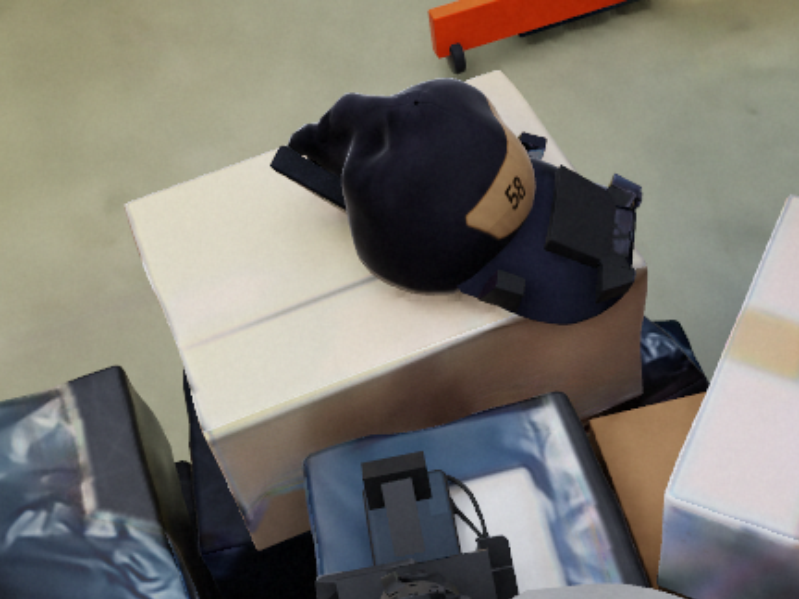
To pick up the dark cap at x=494, y=193, how wide is it across?
A: 23.3 centimetres
B: 15.8 centimetres
B
If you measured the dark cap at x=494, y=193 with a tape, what would you get along its longest side?
A: 29.3 centimetres
B: 51.3 centimetres
A
